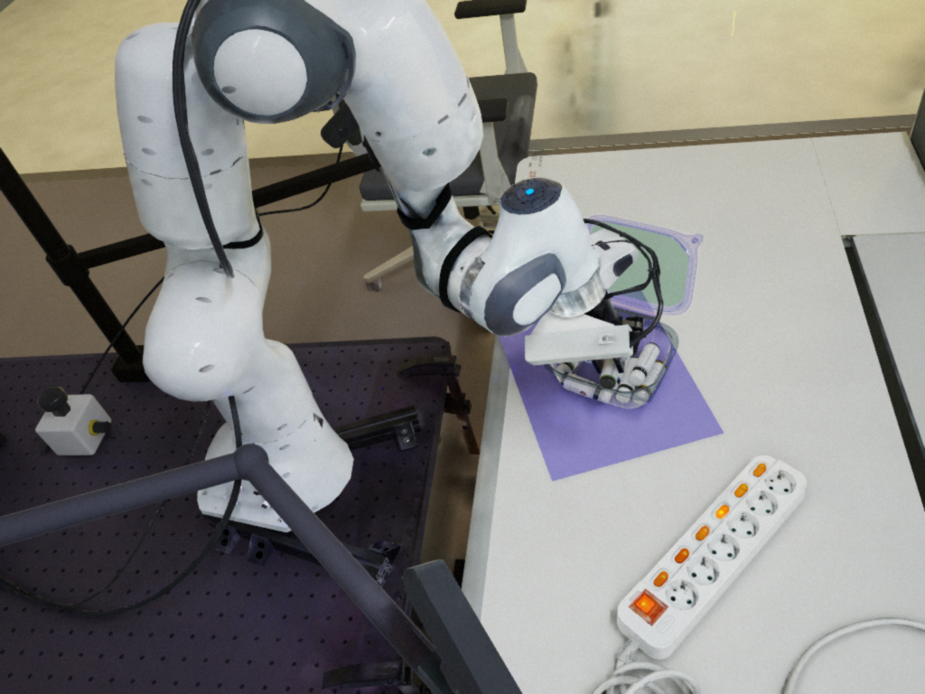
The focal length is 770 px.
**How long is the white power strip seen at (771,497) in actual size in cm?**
34.1

